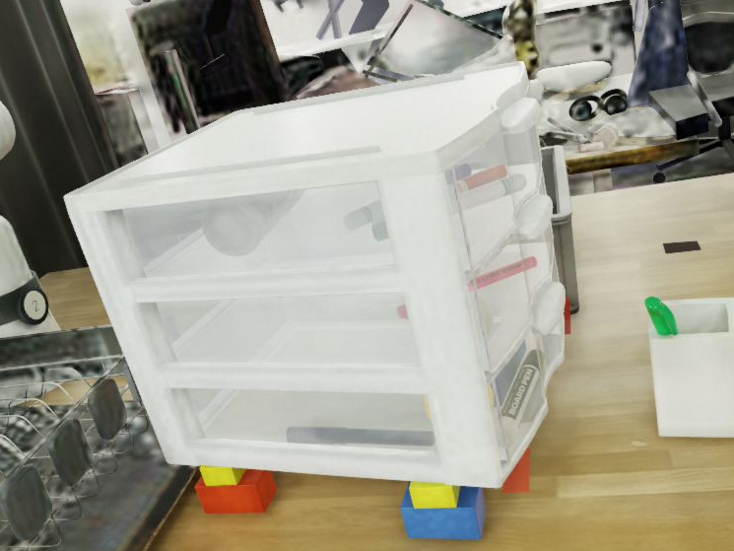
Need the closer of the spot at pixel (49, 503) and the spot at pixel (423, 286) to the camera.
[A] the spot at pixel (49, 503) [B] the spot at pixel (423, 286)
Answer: B
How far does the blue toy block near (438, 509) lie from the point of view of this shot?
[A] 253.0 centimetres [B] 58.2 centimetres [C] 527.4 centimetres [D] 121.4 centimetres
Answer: B
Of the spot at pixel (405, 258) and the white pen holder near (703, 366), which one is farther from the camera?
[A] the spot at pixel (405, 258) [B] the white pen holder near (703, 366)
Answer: B
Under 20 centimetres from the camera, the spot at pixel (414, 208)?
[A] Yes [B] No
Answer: B
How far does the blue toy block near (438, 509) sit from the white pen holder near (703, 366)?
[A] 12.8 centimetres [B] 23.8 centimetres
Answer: B
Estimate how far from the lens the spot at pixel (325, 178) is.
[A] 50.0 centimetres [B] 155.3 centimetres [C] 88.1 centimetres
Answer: A
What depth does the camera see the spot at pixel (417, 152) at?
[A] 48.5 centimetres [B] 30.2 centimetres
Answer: A
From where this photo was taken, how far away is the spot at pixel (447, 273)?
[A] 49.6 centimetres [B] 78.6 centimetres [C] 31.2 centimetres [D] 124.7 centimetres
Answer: A
